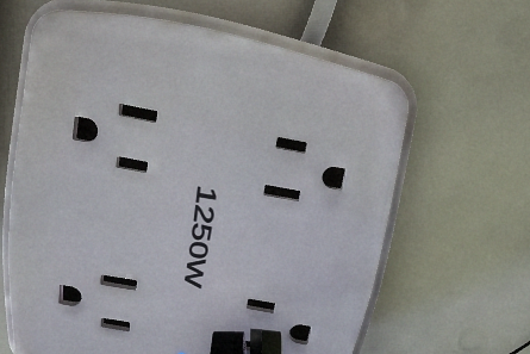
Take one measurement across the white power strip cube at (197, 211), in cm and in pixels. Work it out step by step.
Real size ≈ 9.9 cm
Endpoints: (7, 176), (389, 247)
Size in the image = √((389 − 7)² + (247 − 176)²) = 389 px
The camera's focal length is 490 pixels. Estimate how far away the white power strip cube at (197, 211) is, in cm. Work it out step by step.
Distance from the camera = focal length × real size ÷ size in the image = 490 × 9.9 ÷ 389 = 12.5 cm
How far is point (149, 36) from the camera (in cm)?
11.3
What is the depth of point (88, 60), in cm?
11.5
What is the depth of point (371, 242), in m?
0.128
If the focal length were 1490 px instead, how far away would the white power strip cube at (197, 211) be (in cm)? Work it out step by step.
Distance from the camera = focal length × real size ÷ size in the image = 1490 × 9.9 ÷ 389 = 37.9 cm
